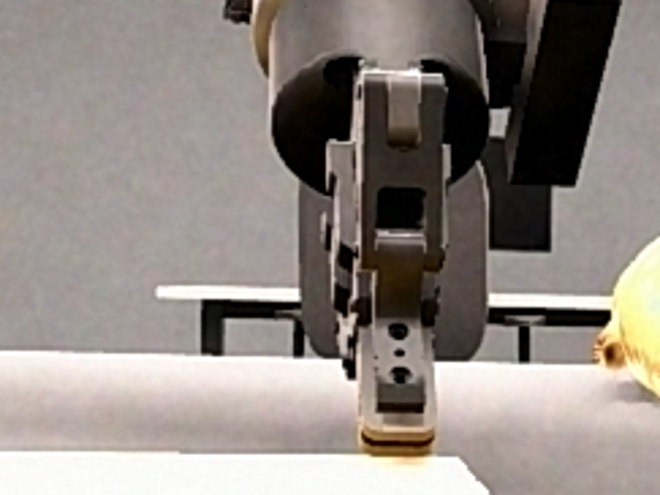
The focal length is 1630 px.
Comparing the surface at 188,422 with the surface at 346,88, the object at greater depth is the surface at 188,422.
Looking through the camera, the surface at 492,55 is about 587 mm away.
A string stretched from the surface at 82,417 to the surface at 188,422 would measure 48 mm.
Of the surface at 321,82 and the surface at 82,417, the more remote from the camera is the surface at 82,417.
The z-distance from the camera to the surface at 457,134 is 560 mm.
The camera is separated from the surface at 569,55 by 565 mm.
